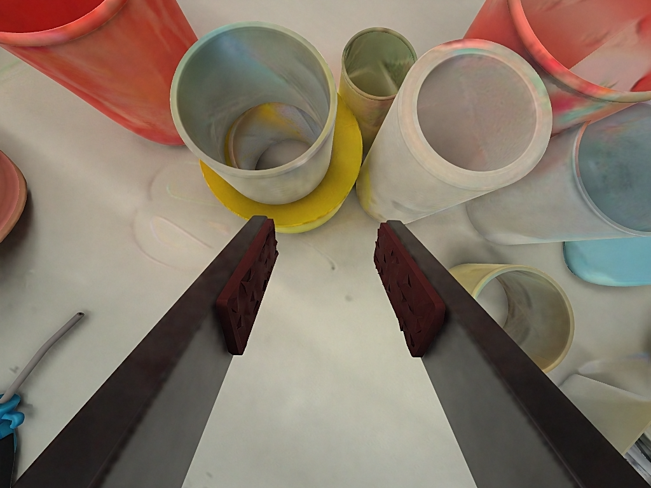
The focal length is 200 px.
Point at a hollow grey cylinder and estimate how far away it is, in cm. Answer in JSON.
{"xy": [210, 82], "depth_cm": 12.5}
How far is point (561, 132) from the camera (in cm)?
14.5
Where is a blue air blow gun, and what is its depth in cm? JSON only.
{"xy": [9, 401], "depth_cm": 18.5}
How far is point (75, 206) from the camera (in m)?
0.207
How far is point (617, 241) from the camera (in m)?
0.201
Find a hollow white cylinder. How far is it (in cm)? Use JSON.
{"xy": [465, 118], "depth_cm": 14.7}
